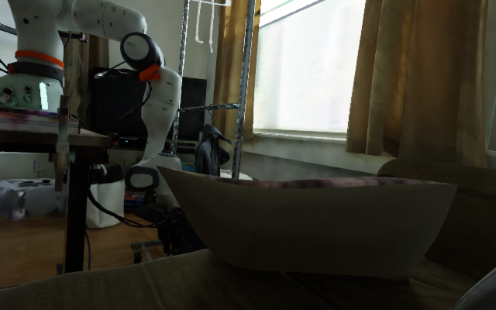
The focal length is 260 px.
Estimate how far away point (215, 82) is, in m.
2.584
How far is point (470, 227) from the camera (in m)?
0.768
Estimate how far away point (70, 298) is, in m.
0.391
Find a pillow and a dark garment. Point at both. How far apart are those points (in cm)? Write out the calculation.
Pillow: pixel (236, 223), depth ≈ 33.2 cm
Dark garment: pixel (208, 148), depth ≈ 92.8 cm
Gap across the image ≈ 16.7 cm
Depth gap = 92.8 - 33.2 = 59.6 cm
Total distance = √(gap across the image² + depth gap²) = √(16.7² + 59.6²) = 61.9 cm
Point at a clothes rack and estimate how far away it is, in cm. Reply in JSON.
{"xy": [242, 111], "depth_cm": 86.5}
